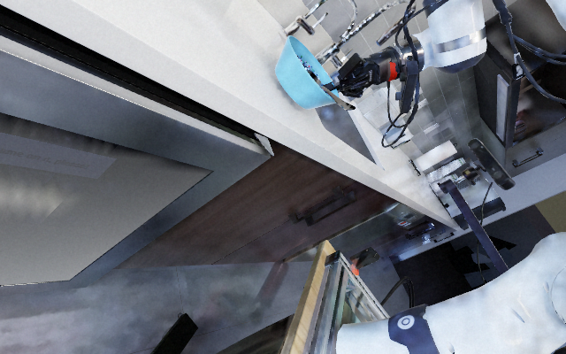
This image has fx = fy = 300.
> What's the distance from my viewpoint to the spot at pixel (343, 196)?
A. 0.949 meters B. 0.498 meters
A
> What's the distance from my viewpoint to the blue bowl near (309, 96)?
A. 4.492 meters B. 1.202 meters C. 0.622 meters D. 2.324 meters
C
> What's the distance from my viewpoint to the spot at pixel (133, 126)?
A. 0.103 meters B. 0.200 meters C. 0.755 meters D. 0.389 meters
D
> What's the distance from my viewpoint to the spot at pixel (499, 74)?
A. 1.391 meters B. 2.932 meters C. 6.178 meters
A
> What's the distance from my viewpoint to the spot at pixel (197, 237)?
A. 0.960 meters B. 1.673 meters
A
